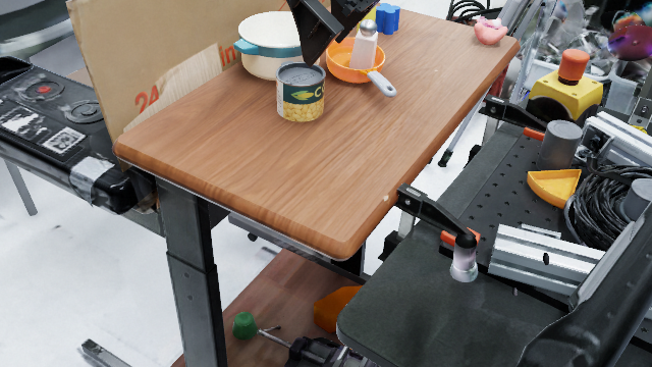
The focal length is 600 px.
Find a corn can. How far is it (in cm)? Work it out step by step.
Location: (289, 100)
Edge pixels: (277, 100), (323, 100)
Size in the image = 323 - 277 = 46 px
Physical size: about 6.2 cm
Depth = focal length * physical size / size in the image = 600 * 6.2 / 46 = 80.9 cm
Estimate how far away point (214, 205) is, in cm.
90.2
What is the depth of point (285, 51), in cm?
85.1
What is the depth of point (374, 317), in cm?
60.4
